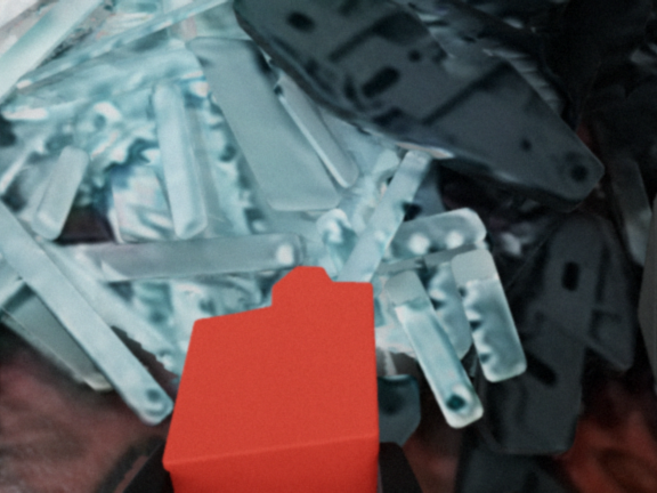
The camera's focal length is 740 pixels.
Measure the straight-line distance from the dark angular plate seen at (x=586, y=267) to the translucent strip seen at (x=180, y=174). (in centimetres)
approx. 13.0 centimetres
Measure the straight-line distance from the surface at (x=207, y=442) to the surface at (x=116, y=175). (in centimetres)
approx. 17.0 centimetres
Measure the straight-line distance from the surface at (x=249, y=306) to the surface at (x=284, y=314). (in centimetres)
approx. 11.3 centimetres
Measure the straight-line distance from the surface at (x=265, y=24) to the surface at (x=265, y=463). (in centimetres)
approx. 16.1 centimetres
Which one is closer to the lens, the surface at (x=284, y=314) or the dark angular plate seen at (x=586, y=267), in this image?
the surface at (x=284, y=314)
